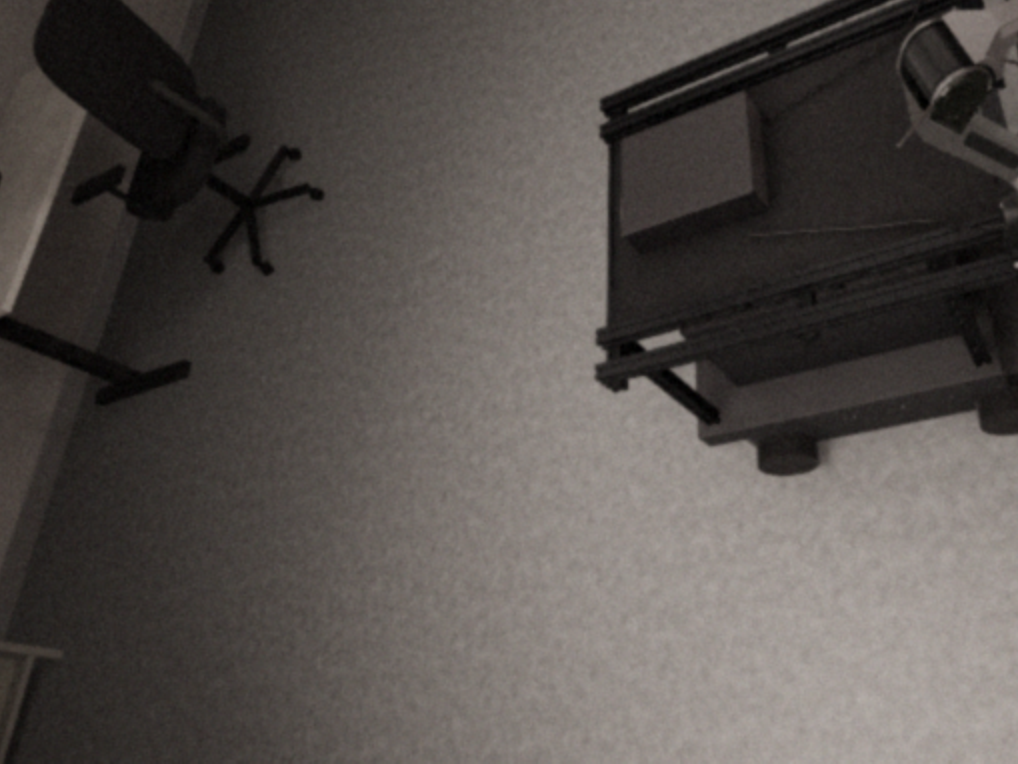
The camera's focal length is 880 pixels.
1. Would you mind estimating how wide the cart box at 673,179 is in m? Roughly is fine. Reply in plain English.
0.3 m or so.
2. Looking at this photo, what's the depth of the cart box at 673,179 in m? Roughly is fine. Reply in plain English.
It's 1.6 m away.
